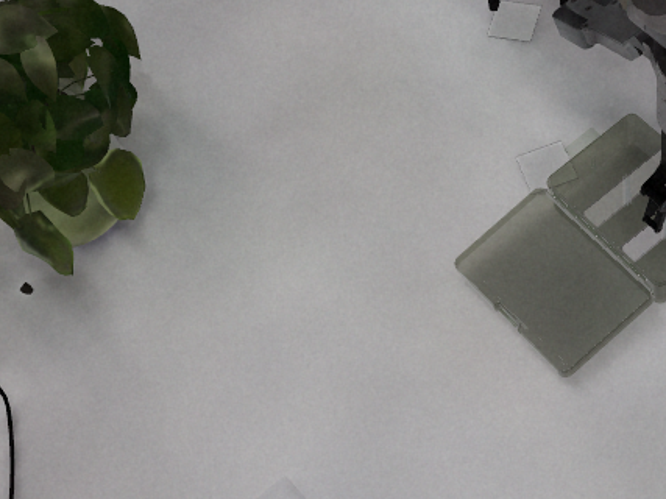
Please verify whether the lens is less than 3.3 meters from the small clear panel at (520, 25).
Yep

depth from camera for the point at (33, 166)
1.21 meters

i need the depth for the green plant at (56, 155)
1.24 meters

Estimate how far from the lens the point at (52, 169) is.
1.21 meters

